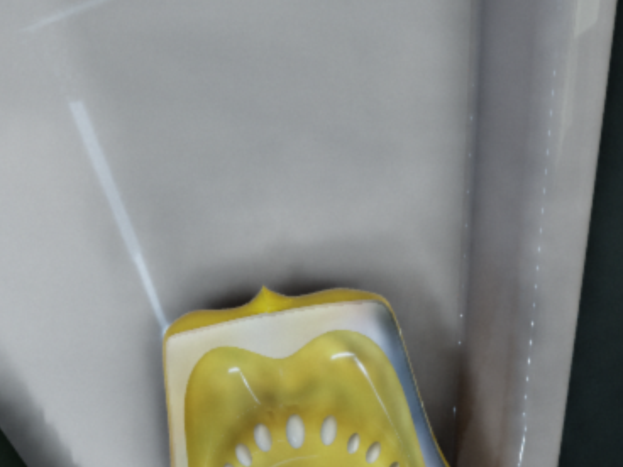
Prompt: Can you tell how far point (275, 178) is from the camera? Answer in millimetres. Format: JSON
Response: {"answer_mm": 76}

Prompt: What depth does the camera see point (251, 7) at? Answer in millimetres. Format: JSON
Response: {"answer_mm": 71}

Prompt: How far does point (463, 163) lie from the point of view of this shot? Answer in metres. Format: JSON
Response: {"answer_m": 0.075}

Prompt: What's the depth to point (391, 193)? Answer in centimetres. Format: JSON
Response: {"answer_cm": 7.6}

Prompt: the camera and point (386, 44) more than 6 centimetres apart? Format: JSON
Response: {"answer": true}

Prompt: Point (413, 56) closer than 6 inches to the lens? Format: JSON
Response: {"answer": true}

